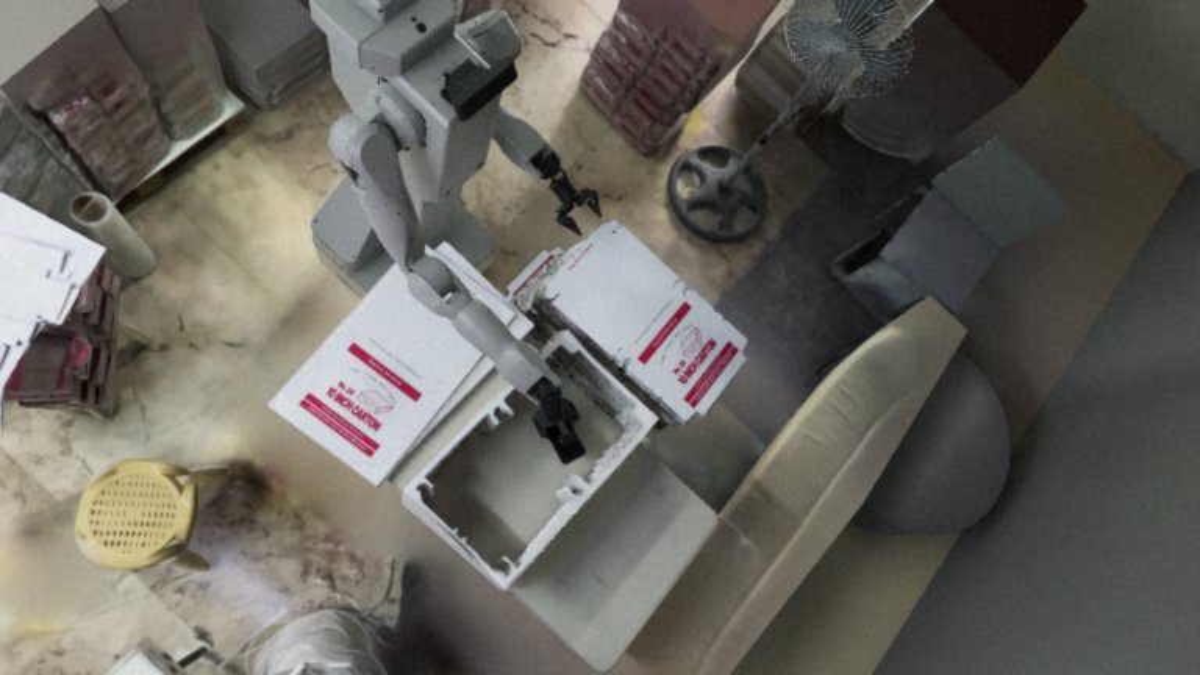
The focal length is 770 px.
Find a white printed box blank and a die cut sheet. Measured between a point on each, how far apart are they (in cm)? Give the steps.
White printed box blank: pixel (383, 377), depth: about 223.2 cm
Die cut sheet: pixel (517, 324), depth: about 238.7 cm
Difference in the image plane: about 40.4 cm
Depth difference = 238.7 - 223.2 = 15.5 cm
Total distance = sqrt(difference in the image plane^2 + depth difference^2) = sqrt(40.4^2 + 15.5^2) = 43.3 cm
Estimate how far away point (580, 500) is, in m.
2.149
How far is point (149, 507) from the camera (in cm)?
228.8
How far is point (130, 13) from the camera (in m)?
2.258
